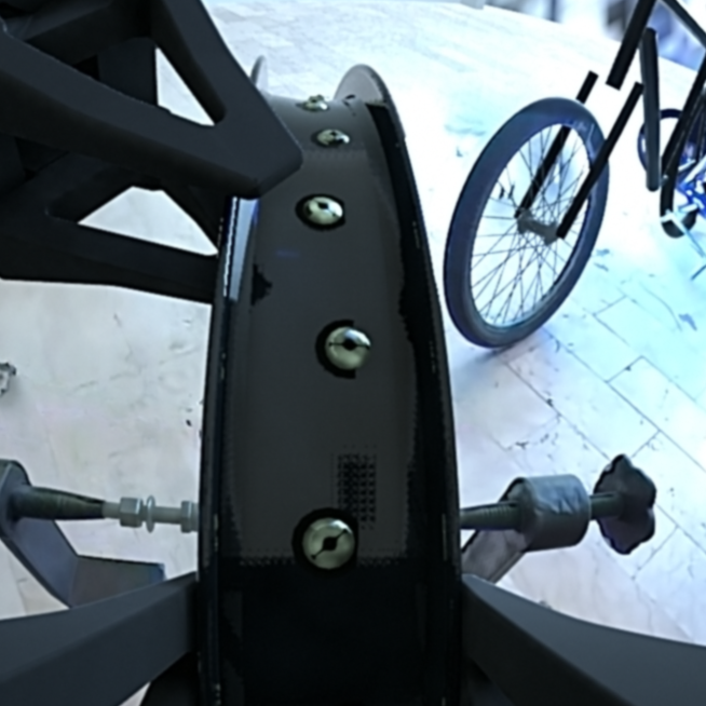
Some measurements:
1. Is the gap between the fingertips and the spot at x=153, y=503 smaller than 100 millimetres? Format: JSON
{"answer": false}
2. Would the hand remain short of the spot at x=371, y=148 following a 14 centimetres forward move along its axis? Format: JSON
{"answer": false}
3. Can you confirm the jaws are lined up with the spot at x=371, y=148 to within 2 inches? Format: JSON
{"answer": false}
